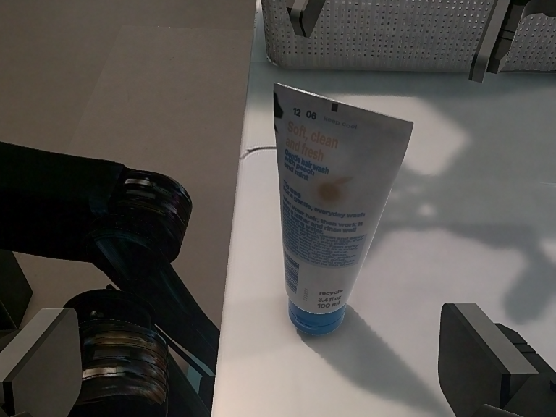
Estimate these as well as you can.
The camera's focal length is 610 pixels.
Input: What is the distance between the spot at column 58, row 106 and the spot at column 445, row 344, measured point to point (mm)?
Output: roughly 1710 millimeters
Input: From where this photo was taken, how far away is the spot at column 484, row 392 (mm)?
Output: I'd estimate 116 millimeters.
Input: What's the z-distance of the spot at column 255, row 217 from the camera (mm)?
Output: 409 millimeters, roughly.
